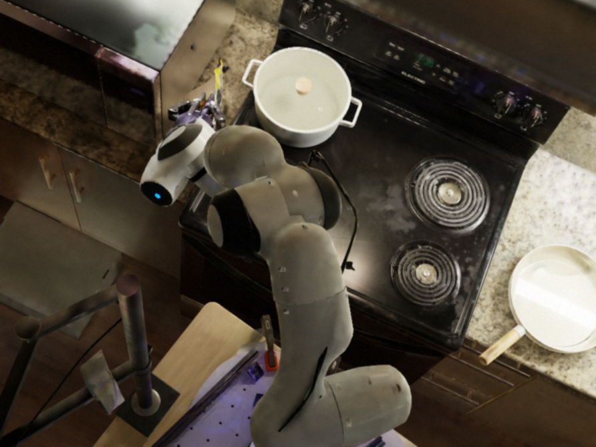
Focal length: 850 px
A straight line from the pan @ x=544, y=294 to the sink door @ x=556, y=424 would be 1.7 ft long.
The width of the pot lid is 0.8 ft.
